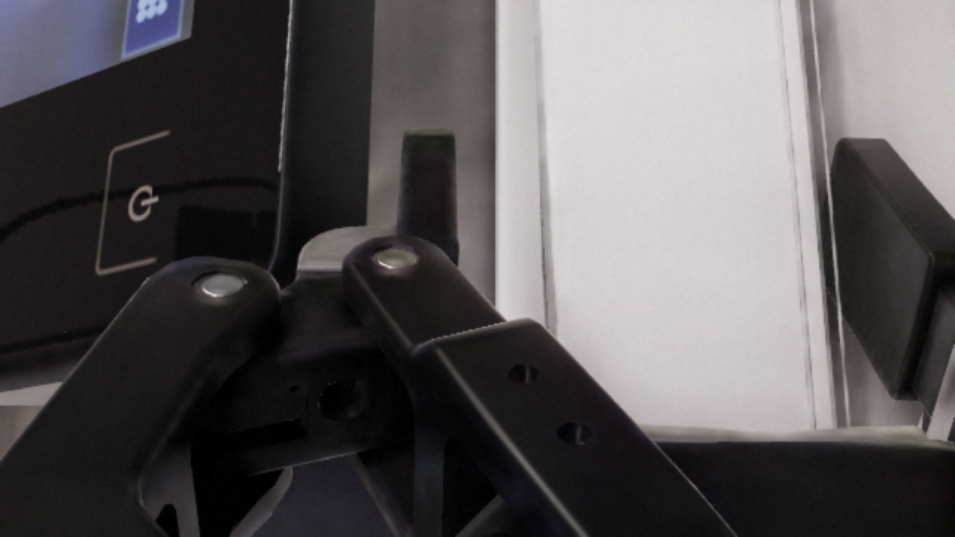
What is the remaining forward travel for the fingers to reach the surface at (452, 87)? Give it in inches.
approximately 3 in
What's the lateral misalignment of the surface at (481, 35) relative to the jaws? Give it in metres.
left by 0.02 m
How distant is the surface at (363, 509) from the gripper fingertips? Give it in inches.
approximately 8 in
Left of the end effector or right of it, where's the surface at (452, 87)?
left
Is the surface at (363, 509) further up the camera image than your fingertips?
no
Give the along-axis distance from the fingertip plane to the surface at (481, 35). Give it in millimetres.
approximately 76 mm
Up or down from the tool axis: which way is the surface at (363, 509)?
down
